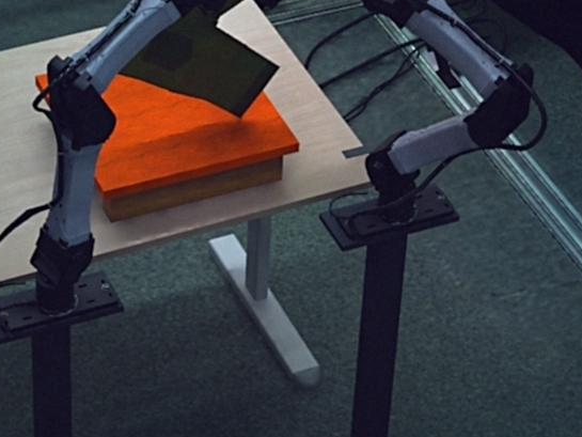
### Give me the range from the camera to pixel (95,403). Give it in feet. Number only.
16

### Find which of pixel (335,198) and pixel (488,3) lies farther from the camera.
pixel (488,3)

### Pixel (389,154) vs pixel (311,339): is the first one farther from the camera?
No

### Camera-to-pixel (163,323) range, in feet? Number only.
17

